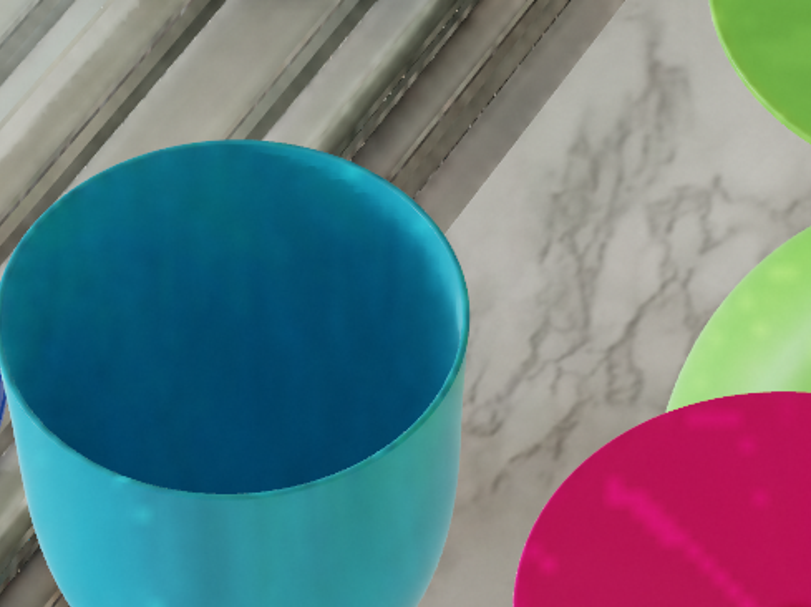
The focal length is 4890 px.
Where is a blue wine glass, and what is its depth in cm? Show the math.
Pixel: (150, 375)
Endpoints: (51, 571), (434, 571)
Span in pixels = 434 − 51 = 383 px
Actual span ≈ 6.9 cm
Depth = focal length × actual span / span in pixels = 4890 × 6.9 / 383 = 88.1 cm
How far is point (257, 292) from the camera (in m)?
0.915
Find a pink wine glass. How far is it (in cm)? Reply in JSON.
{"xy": [684, 591], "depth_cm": 65.4}
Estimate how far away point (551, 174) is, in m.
1.109
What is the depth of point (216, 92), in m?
1.120
